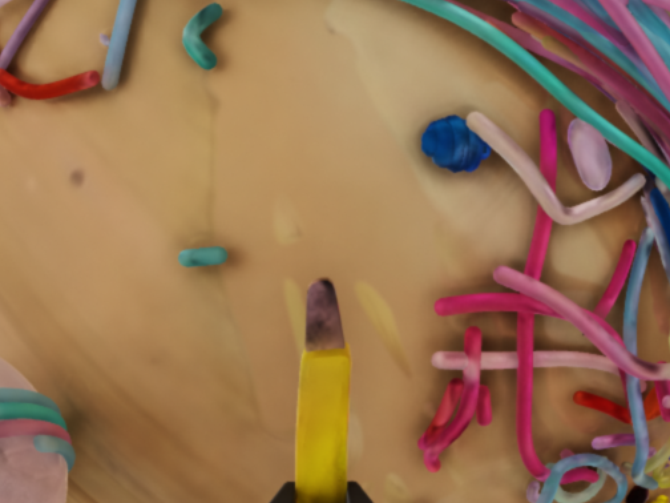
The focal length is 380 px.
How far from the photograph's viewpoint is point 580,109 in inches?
4.53

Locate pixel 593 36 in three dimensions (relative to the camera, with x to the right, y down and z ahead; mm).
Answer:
(90, -73, 95)

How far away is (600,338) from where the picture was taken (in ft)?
0.37

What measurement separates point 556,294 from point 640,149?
2.68 inches

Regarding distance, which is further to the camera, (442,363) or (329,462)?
(442,363)

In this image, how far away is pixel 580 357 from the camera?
0.454ft

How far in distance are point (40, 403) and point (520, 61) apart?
223 millimetres

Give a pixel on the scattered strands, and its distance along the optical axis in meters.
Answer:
[477,362], 0.129 meters

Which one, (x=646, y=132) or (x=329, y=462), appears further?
(x=646, y=132)

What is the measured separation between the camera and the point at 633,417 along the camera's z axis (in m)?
0.12

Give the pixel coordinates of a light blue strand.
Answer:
(112,75)

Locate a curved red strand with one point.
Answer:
(11, 87)

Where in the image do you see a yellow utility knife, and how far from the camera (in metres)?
(318, 459), 0.086 metres

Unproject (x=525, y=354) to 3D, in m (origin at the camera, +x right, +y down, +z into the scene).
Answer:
(0.074, 0.040, 0.131)

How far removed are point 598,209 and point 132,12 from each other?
205 mm

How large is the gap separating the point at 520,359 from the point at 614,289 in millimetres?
55

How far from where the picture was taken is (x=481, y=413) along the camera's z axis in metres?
0.14

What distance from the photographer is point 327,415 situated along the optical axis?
3.31 inches

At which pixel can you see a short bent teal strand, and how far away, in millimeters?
(189, 37), 116 millimeters

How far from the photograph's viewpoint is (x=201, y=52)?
11.7cm

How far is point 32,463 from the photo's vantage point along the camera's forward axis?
0.296ft
